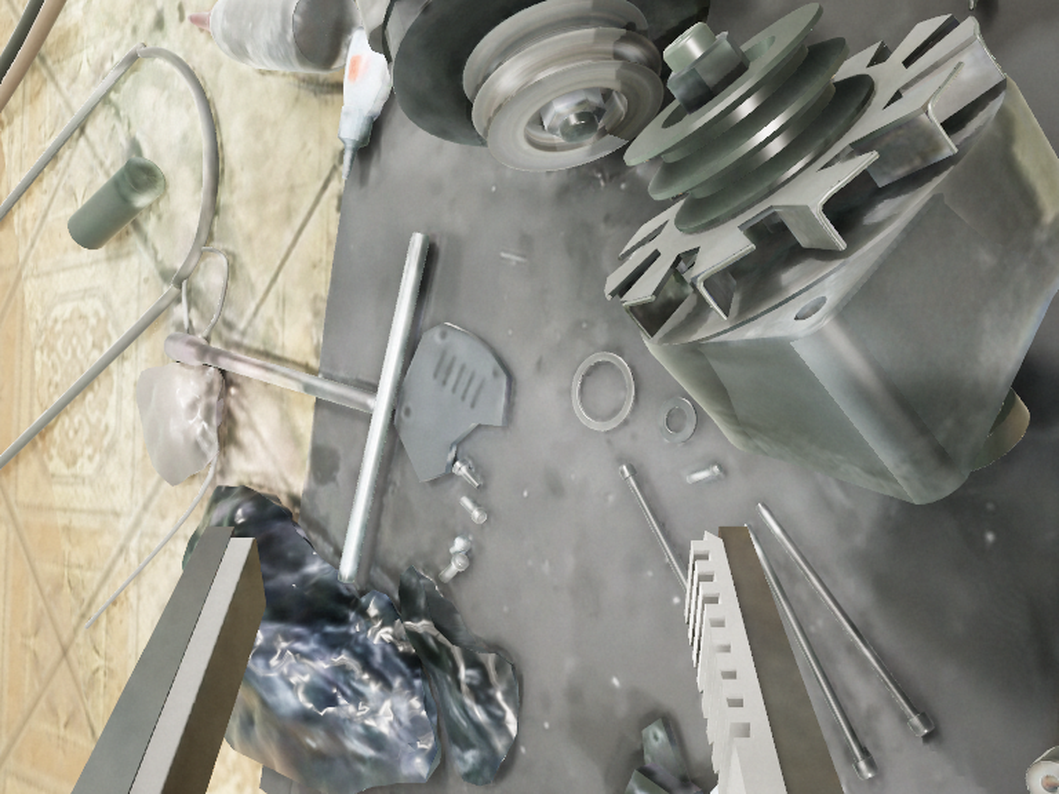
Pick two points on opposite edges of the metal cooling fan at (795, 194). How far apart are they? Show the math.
Real size ≈ 12.6 cm
Opposite edges: (635, 324), (984, 42)
Size in the image = √((984 - 635)² + (324 - 42)²) = 449 px
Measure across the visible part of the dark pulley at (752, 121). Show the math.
Real size ≈ 7.1 cm
Opposite edges: (656, 199), (848, 44)
Size in the image = √((848 - 656)² + (199 - 44)²) = 247 px
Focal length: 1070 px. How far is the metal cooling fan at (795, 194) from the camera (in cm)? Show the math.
Depth = focal length · real size / size in the image = 1070 · 12.6 / 449 = 30.0 cm
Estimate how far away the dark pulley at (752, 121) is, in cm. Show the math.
Depth = focal length · real size / size in the image = 1070 · 7.1 / 247 = 30.8 cm
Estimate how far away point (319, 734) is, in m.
0.562
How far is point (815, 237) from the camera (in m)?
0.290
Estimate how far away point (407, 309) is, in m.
0.572
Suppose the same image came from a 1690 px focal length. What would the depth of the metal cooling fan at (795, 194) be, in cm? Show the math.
Depth = focal length · real size / size in the image = 1690 · 12.6 / 449 = 47.4 cm
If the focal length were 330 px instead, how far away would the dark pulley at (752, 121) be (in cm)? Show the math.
Depth = focal length · real size / size in the image = 330 · 7.1 / 247 = 9.5 cm
